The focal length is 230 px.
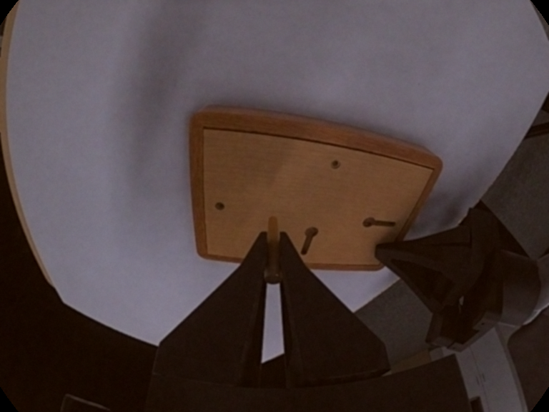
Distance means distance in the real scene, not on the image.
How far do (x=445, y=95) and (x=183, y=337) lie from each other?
196 millimetres

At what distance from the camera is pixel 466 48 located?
0.302 ft

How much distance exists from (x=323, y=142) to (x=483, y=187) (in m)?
0.193

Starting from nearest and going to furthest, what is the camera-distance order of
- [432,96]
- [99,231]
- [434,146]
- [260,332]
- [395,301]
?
[260,332] → [432,96] → [434,146] → [99,231] → [395,301]

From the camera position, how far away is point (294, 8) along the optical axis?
3.64 inches

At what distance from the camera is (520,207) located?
94.9 cm

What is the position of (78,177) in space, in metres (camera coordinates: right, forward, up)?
(-0.180, 0.151, 0.026)

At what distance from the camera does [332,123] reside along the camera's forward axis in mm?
128

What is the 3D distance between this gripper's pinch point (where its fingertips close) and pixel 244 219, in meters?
0.046

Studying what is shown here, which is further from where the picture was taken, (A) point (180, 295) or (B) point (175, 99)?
(A) point (180, 295)

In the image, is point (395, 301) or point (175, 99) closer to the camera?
point (175, 99)

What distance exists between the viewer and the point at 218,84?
12.0cm

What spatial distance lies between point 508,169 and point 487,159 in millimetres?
1316

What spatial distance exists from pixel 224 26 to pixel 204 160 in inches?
3.20

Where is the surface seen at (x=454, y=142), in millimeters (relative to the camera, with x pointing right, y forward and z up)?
(147, 138, 52)

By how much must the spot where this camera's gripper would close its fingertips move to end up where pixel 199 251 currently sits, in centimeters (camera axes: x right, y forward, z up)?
(-6.1, 6.2, -2.0)

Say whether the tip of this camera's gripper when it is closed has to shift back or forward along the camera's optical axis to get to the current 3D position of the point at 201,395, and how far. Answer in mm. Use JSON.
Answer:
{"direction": "back", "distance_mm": 82}

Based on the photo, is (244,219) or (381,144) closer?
(381,144)

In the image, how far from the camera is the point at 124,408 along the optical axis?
660 millimetres

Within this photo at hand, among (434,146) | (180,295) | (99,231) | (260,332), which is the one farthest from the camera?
(180,295)

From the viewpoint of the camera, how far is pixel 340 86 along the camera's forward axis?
0.121 meters

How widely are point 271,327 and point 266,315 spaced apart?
0.045 meters

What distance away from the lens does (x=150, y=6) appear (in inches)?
3.31

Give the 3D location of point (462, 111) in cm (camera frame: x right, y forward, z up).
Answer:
(14.6, 12.3, 7.3)

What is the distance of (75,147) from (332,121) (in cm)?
20.5

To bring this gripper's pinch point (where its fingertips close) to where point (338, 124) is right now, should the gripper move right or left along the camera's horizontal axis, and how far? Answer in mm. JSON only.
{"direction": "right", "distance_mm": 40}

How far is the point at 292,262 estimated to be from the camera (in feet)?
0.255
